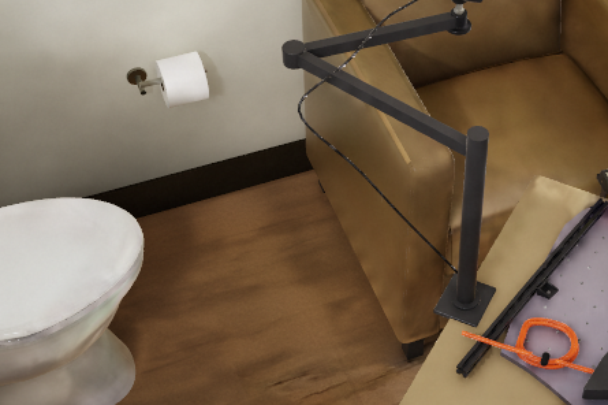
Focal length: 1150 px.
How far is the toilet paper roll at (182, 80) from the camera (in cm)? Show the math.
Actual size ≈ 12.0 cm
Edges: (176, 56), (188, 103)
Size in pixels = √((188 - 176)² + (103 - 56)²) = 49 px
Depth = focal length × actual size / size in pixels = 1150 × 12.0 / 49 = 281.6 cm
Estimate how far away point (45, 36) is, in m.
2.69
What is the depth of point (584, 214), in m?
2.20
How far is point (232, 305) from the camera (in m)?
2.99
